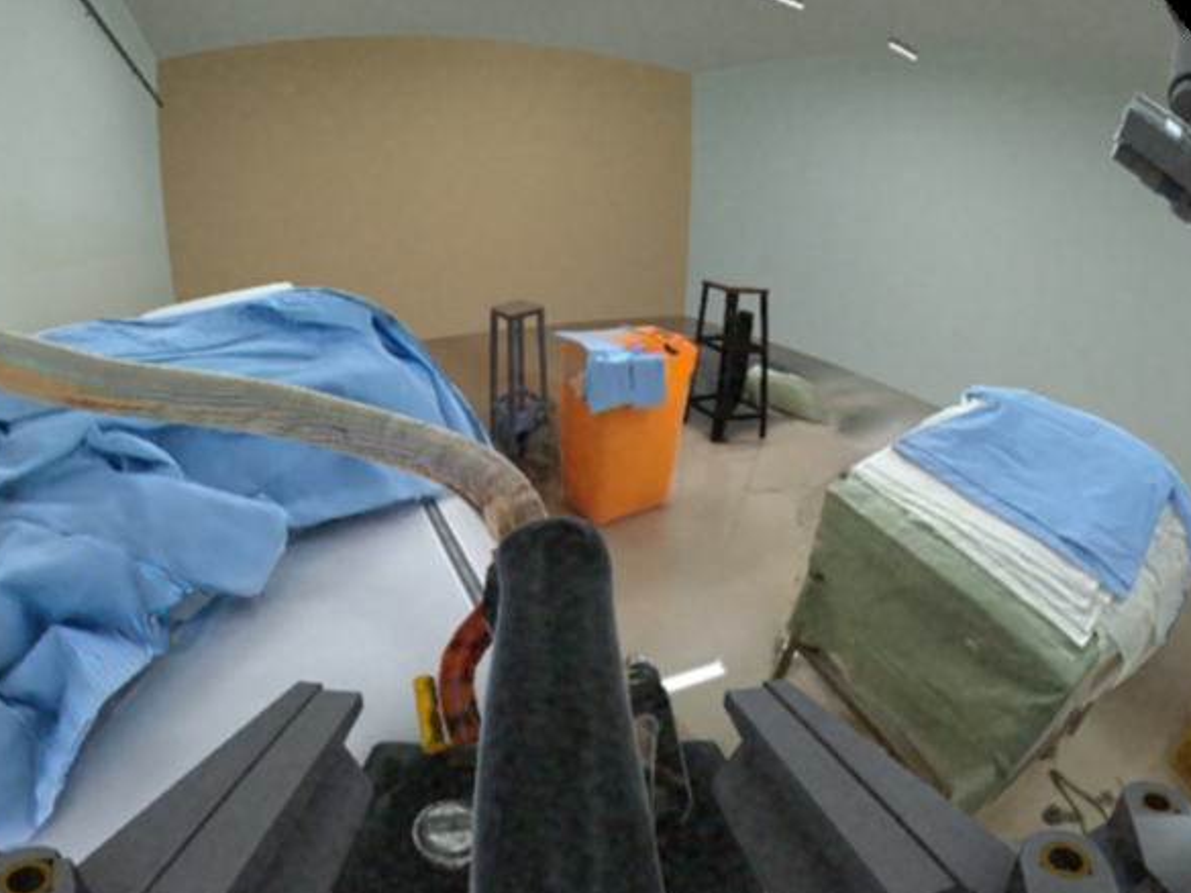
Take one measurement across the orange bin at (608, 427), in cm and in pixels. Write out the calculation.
Actual span ≈ 42.7 cm
Edge pixels: (563, 429), (682, 421)
Span in pixels = √((682 - 563)² + (429 - 421)²) = 119 px
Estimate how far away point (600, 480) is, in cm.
190.9
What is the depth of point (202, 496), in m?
0.27
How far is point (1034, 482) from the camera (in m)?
0.74
